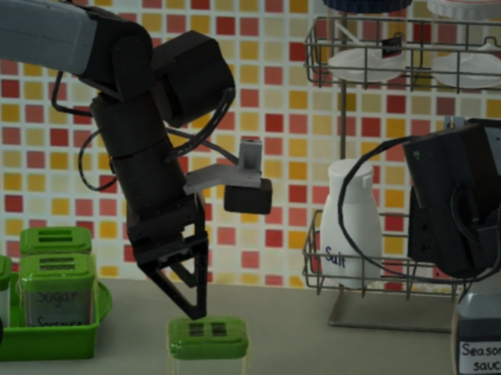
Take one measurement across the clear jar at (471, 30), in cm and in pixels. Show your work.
True size ≈ 3.0 cm
Endpoints: (471, 49), (472, 19)
Apparent size = √((472 − 471)² + (49 − 19)²) = 30 px
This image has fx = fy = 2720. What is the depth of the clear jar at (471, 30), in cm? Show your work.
Distance = focal length × true size ÷ apparent size = 2720 × 3.0 ÷ 30 = 272.0 cm
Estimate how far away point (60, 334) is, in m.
2.619
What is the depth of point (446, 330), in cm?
269.1
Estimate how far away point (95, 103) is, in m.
2.419
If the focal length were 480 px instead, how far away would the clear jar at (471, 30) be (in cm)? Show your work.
Distance = focal length × true size ÷ apparent size = 480 × 3.0 ÷ 30 = 48.0 cm
